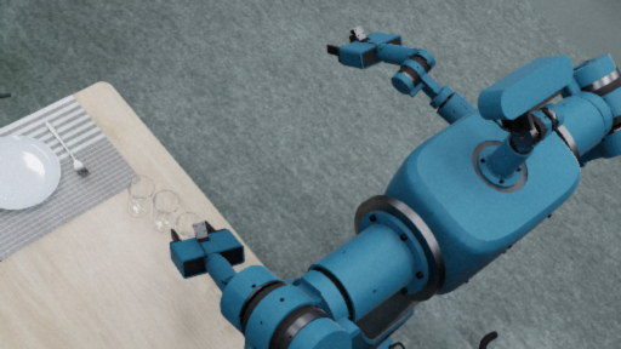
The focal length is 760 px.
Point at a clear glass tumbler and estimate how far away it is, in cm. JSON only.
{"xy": [163, 206], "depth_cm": 184.4}
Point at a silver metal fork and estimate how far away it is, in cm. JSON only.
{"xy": [77, 164], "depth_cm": 187.3}
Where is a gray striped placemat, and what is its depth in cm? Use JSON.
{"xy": [63, 206], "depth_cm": 181.2}
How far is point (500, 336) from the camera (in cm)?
263.4
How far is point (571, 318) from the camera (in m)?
2.747
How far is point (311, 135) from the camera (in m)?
2.850
